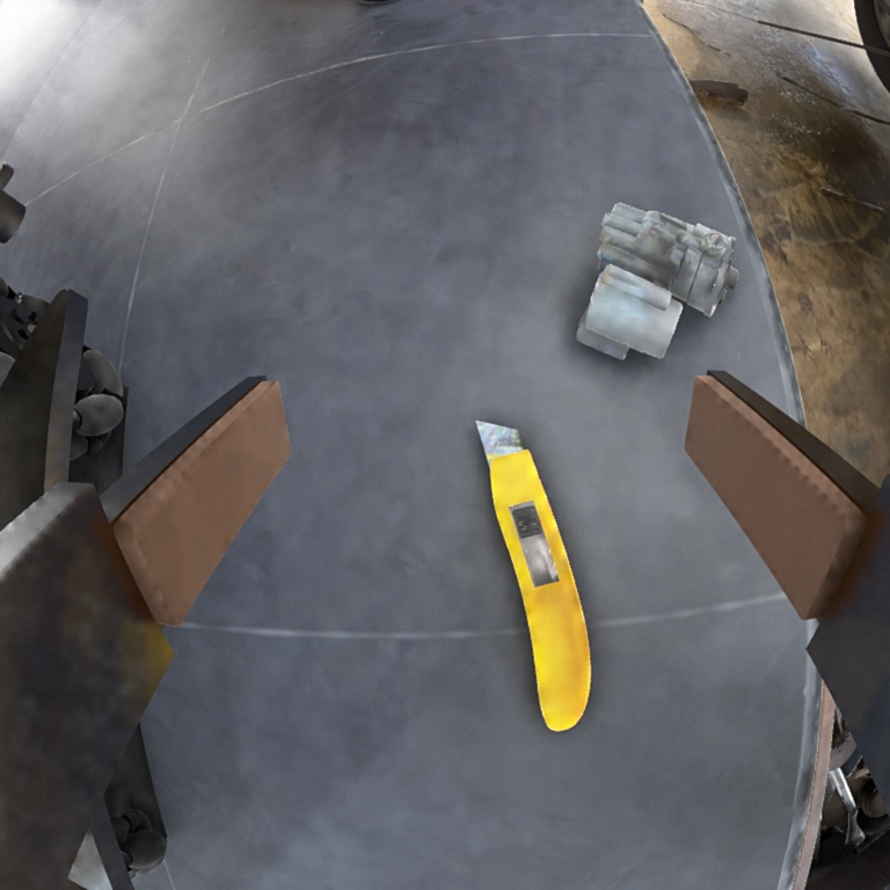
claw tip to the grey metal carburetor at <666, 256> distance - 0.162 m
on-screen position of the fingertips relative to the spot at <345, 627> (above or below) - above
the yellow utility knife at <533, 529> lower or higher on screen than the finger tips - lower
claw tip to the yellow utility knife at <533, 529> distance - 0.133 m
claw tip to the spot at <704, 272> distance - 0.163 m
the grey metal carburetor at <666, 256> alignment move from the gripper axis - right 0.083 m, up 0.021 m
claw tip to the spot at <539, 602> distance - 0.143 m
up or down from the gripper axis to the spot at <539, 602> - down
